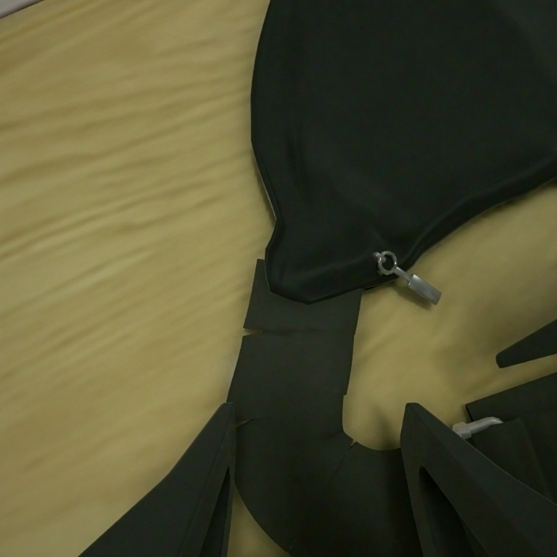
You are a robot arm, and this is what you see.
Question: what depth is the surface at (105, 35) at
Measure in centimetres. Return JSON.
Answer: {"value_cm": 19.4}

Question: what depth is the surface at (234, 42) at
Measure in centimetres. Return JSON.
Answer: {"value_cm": 19.3}

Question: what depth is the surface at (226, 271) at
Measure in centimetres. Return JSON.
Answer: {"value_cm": 15.8}

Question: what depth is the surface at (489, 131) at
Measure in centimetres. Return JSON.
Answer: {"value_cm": 16.5}

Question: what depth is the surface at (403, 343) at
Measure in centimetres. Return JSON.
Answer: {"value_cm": 14.9}

